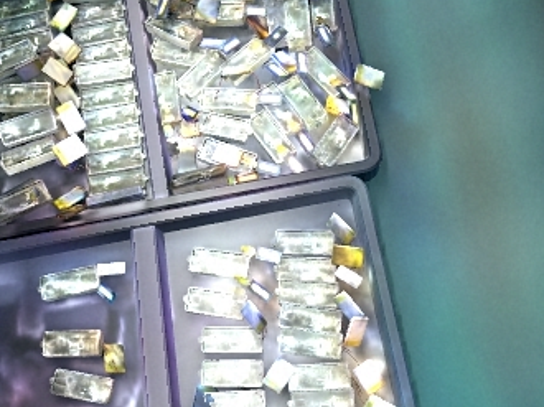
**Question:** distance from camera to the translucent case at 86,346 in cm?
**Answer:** about 65.4 centimeters

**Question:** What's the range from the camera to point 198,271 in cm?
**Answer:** about 67.7 centimeters

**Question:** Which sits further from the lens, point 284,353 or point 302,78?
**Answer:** point 302,78

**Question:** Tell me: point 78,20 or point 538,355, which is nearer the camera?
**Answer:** point 538,355

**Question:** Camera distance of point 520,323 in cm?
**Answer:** about 66.7 centimeters

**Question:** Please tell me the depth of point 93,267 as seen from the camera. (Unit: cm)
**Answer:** about 68.7 centimeters

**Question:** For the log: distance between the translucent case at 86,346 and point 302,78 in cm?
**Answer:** about 35.9 centimeters

